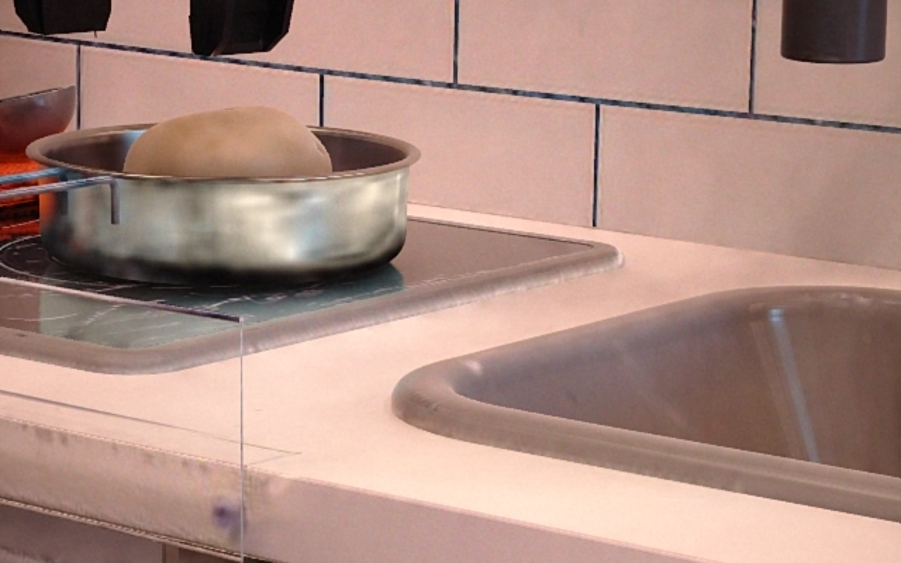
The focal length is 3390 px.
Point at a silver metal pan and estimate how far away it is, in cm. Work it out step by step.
Position in the image: (125, 209)
Edge pixels: (39, 201), (406, 208)
Span in the image = √((406 − 39)² + (208 − 201)²) = 367 px
Physical span ≈ 9.1 cm
Distance = focal length × physical span ÷ span in the image = 3390 × 9.1 ÷ 367 = 84.1 cm
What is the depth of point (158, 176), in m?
0.812
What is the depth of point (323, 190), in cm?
82.2
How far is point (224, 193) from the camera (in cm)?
81.4
